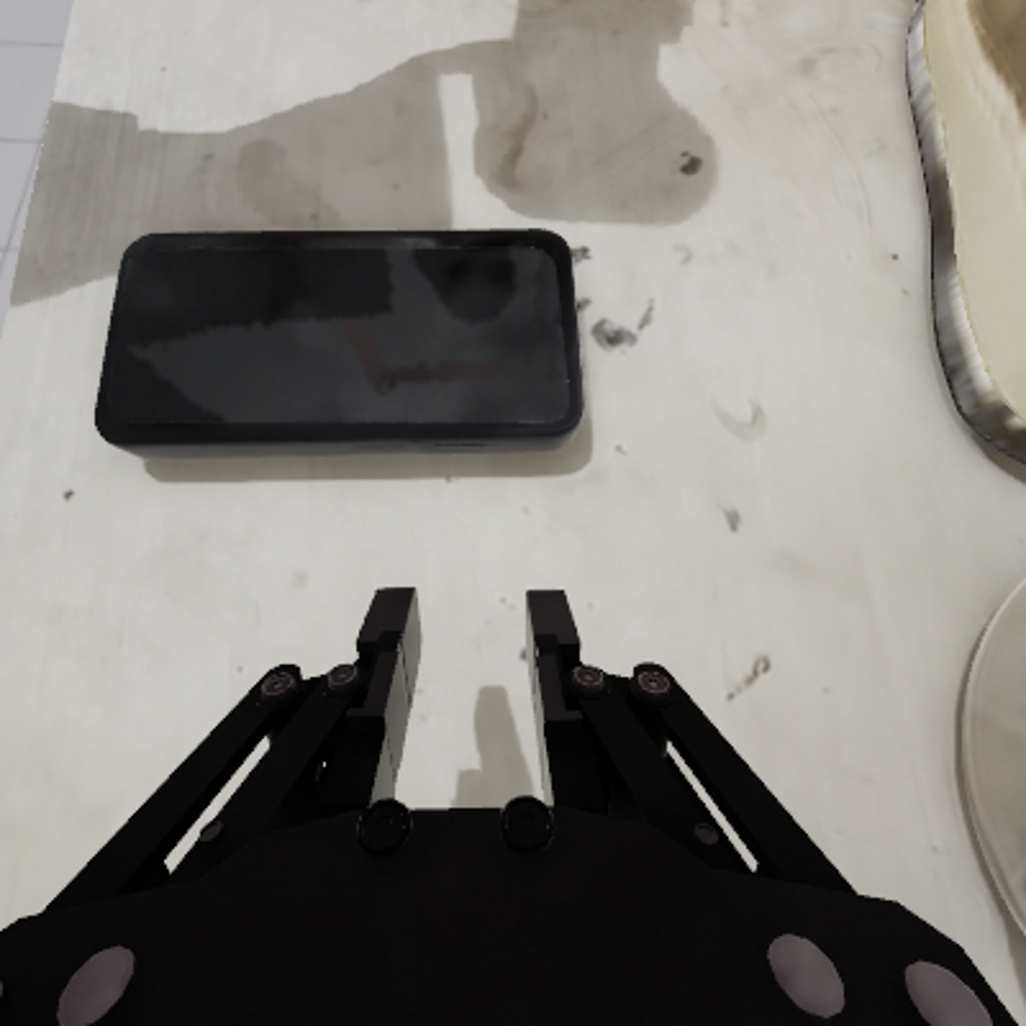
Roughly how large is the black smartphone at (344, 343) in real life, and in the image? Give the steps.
Physical size ≈ 16.2 cm
Opposite edges: (105, 346), (579, 341)
Apparent size = √((579 − 105)² + (346 − 341)²) = 474 px
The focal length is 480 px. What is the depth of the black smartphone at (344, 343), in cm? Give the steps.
Depth = focal length × physical size / apparent size = 480 × 16.2 / 474 = 16.4 cm
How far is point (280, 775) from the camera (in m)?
0.062
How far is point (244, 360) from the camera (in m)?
0.162
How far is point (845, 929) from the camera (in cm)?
4.3
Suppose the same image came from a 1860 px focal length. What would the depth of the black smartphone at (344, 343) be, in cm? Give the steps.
Depth = focal length × physical size / apparent size = 1860 × 16.2 / 474 = 63.6 cm
